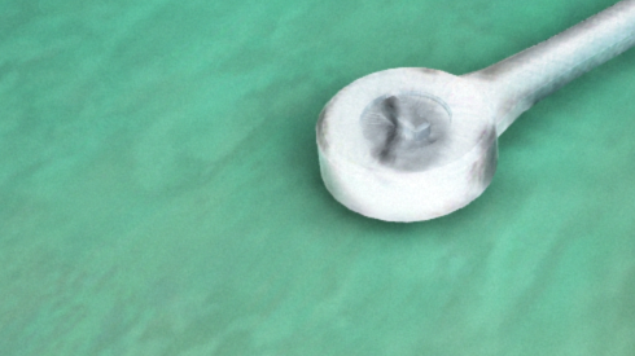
estimated depth of the white wrench @ (410,148): 10 inches
pixel (450,104) distance to camera: 11 inches
pixel (554,69) camera distance: 11 inches
depth at pixel (350,190): 10 inches
line length the white wrench @ (410,148) to pixel (516,100): 1 inch
